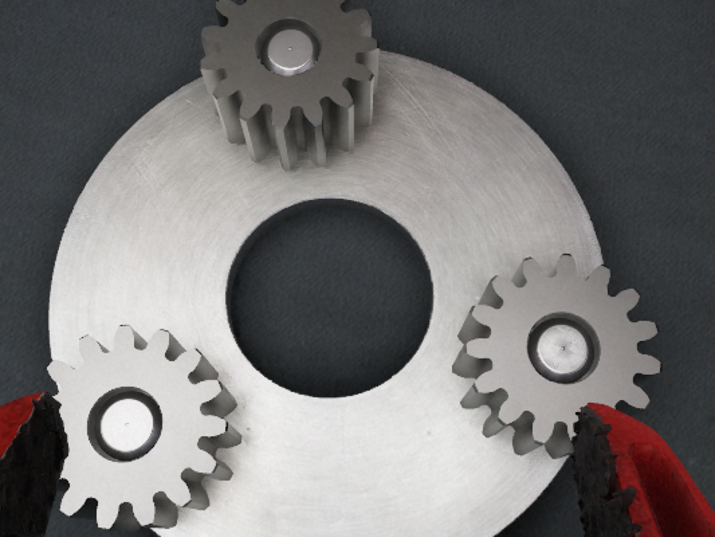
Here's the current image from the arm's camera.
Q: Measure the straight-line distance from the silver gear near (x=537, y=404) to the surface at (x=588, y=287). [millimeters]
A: Approximately 28 mm.
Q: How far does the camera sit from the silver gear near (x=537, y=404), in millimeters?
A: Approximately 191 mm.
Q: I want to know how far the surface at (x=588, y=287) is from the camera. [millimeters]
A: Approximately 198 mm.
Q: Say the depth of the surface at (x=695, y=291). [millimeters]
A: Approximately 234 mm.
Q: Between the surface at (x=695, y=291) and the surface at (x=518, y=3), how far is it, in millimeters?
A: Approximately 94 mm.
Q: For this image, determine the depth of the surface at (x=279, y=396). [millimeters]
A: Approximately 218 mm.
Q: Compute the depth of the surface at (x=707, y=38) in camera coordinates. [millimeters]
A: Approximately 255 mm.
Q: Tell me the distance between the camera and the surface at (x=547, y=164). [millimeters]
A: Approximately 235 mm.
